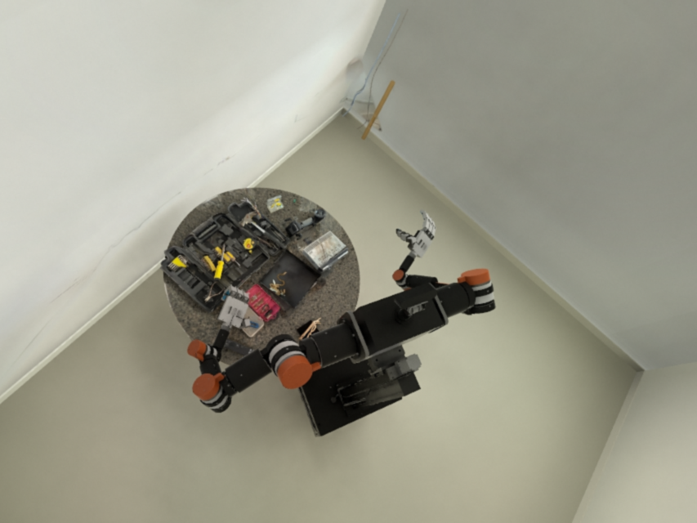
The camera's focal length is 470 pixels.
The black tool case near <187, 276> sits 221cm from the camera.
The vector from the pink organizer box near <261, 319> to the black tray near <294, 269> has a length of 32cm.
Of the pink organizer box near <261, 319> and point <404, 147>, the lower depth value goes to the pink organizer box near <261, 319>.
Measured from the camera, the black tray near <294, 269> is 238cm away.
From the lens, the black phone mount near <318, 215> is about 248cm away.
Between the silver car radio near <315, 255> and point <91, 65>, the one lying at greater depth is the silver car radio near <315, 255>.
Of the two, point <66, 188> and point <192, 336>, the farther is point <192, 336>.
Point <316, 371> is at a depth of 260cm.
